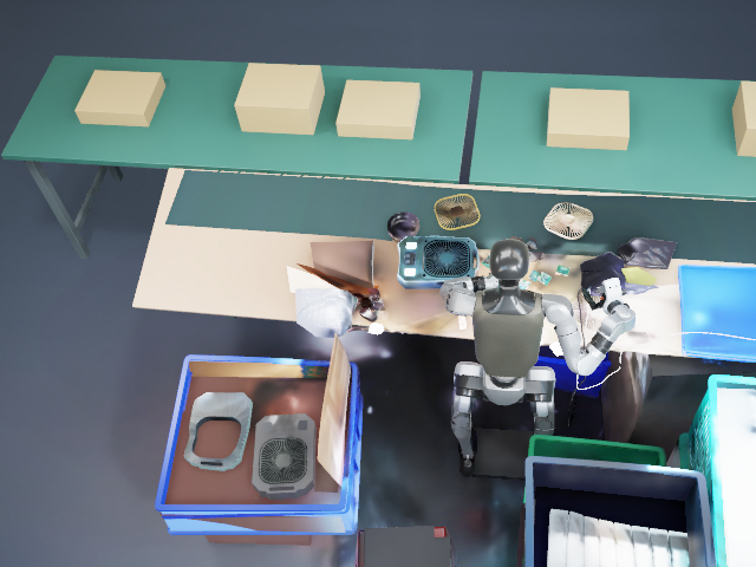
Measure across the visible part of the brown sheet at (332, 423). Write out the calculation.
True span ≈ 49.3 cm
Edge pixels: (327, 492), (340, 341)
Apparent span = sqrt((340 - 327)^2 + (492 - 341)^2) = 152 px
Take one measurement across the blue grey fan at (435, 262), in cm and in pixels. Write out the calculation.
True span ≈ 27.5 cm
Edge pixels: (399, 262), (479, 262)
Apparent span = 479 - 399 = 80 px
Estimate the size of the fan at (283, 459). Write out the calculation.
True span ≈ 28.8 cm
Edge pixels: (282, 499), (285, 414)
Apparent span = sqrt((285 - 282)^2 + (499 - 414)^2) = 85 px
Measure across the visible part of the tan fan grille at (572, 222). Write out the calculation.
True span ≈ 15.2 cm
Edge pixels: (550, 211), (586, 229)
Apparent span = sqrt((586 - 550)^2 + (229 - 211)^2) = 40 px
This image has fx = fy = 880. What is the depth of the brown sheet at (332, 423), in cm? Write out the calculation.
Distance from the camera = focal length * true span / apparent span = 880 * 49.3 / 152 = 285.4 cm
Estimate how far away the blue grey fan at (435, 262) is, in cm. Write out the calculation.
Distance from the camera = focal length * true span / apparent span = 880 * 27.5 / 80 = 302.5 cm
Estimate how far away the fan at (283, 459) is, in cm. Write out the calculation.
Distance from the camera = focal length * true span / apparent span = 880 * 28.8 / 85 = 298.2 cm
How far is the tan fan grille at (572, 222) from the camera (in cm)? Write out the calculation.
Distance from the camera = focal length * true span / apparent span = 880 * 15.2 / 40 = 334.4 cm
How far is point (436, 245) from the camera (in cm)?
309.6
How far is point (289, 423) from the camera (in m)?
2.98
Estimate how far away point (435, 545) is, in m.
2.80
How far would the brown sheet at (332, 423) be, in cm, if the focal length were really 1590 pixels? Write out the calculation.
Distance from the camera = focal length * true span / apparent span = 1590 * 49.3 / 152 = 515.7 cm
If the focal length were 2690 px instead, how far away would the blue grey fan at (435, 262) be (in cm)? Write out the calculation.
Distance from the camera = focal length * true span / apparent span = 2690 * 27.5 / 80 = 924.7 cm
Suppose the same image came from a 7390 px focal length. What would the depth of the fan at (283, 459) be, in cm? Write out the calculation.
Distance from the camera = focal length * true span / apparent span = 7390 * 28.8 / 85 = 2503.9 cm
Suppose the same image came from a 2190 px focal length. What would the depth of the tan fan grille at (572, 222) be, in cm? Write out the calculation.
Distance from the camera = focal length * true span / apparent span = 2190 * 15.2 / 40 = 832.2 cm
